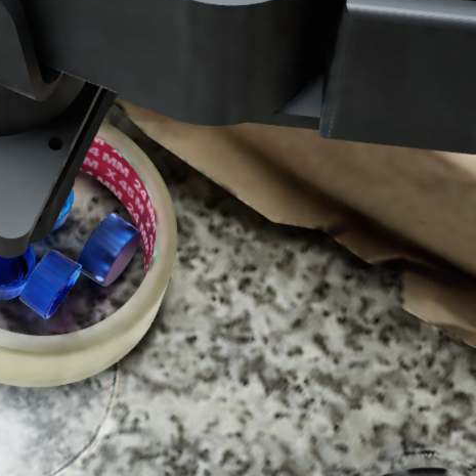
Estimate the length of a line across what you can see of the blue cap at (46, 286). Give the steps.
Physical span: about 2.0 cm
Edges: (32, 309), (67, 256)
Span in pixels = sqrt((67 - 32)^2 + (309 - 256)^2) = 64 px
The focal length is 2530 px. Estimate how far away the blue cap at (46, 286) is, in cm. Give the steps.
Depth = focal length * physical span / span in pixels = 2530 * 2.0 / 64 = 79.1 cm
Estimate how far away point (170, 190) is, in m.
0.834
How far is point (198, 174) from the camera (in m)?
0.837
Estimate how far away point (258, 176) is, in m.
0.819
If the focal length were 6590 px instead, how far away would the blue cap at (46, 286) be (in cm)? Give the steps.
Depth = focal length * physical span / span in pixels = 6590 * 2.0 / 64 = 205.9 cm
